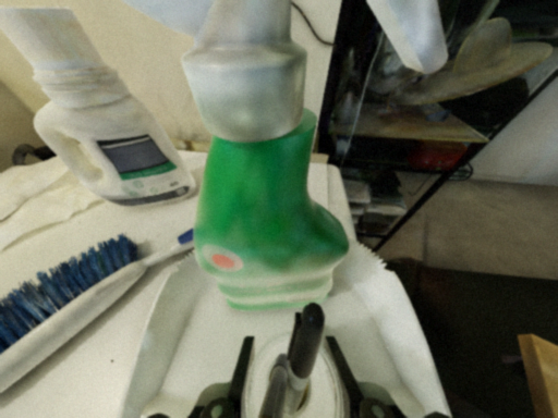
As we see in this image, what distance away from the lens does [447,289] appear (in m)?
1.165

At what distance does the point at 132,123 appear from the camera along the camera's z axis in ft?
0.687

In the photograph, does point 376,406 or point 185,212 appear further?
point 185,212

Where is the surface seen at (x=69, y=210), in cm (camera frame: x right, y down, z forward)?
(-36.4, 0.3, 28.9)

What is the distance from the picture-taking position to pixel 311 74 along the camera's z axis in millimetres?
364

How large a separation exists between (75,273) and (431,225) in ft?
6.861

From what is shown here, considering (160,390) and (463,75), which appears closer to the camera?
(160,390)

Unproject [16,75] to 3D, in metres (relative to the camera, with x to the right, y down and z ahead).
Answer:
(-0.728, -0.371, 0.464)

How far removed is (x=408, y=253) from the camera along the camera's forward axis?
1.346m

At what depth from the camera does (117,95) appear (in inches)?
7.55

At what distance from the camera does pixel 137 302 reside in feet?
0.659

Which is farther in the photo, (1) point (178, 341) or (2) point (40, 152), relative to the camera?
(2) point (40, 152)

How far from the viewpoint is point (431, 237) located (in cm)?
143.7

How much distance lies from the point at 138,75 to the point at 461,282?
2019 mm

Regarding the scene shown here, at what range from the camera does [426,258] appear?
1.315 metres

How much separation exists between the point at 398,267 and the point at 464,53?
4.040 feet

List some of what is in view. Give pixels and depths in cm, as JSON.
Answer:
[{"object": "white bottle", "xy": [152, 175], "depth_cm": 25.5}, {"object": "green spray bottle", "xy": [256, 216], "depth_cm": 6.9}]

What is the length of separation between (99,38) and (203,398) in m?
0.666
